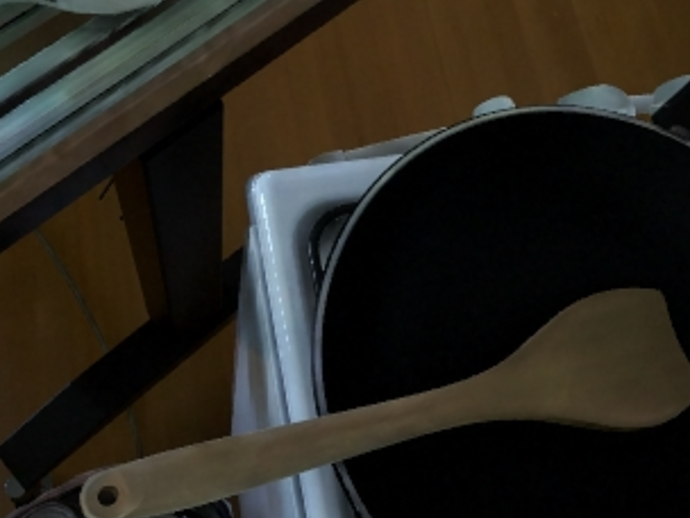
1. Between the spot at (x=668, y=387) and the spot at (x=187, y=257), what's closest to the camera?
The spot at (x=668, y=387).
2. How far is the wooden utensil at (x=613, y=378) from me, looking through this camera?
45.6 centimeters.
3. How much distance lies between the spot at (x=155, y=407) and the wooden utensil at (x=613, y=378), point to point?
103.0 centimeters.
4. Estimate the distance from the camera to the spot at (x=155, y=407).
138.2 centimeters.
